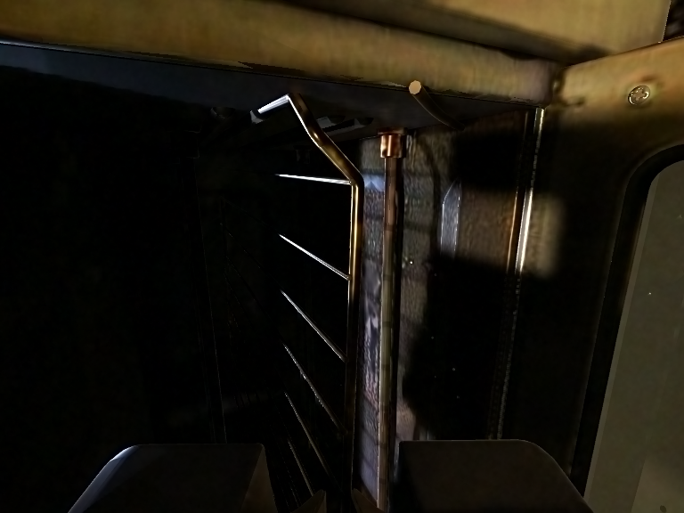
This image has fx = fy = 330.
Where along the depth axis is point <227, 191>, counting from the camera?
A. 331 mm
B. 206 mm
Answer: A. 331 mm
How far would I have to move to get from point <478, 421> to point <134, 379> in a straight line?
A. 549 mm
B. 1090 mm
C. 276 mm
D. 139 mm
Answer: C. 276 mm
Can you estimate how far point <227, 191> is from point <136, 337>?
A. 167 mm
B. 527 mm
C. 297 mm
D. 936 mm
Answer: A. 167 mm
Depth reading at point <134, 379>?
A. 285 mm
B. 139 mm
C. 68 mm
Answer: A. 285 mm
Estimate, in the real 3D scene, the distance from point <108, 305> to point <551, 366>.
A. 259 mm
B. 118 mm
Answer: A. 259 mm
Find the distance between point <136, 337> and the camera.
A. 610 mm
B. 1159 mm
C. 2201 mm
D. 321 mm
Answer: D. 321 mm
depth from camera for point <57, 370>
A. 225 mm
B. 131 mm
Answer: B. 131 mm
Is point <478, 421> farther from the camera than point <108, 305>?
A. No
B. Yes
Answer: A. No
